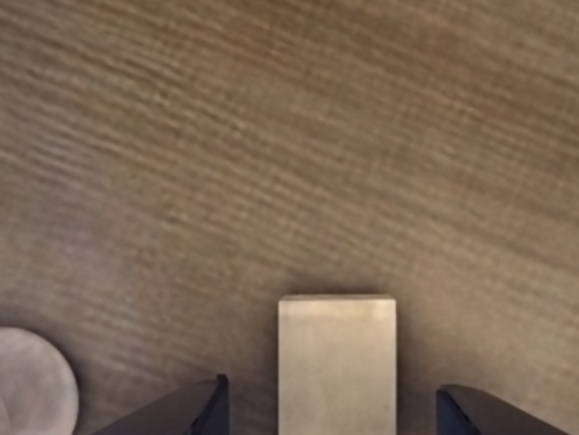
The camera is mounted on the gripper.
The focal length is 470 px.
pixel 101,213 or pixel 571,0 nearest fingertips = Pixel 101,213
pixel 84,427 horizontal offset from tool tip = 7.0 cm to the left
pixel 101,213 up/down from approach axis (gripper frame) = 5.5 cm up
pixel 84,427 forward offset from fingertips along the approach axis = 1.4 cm
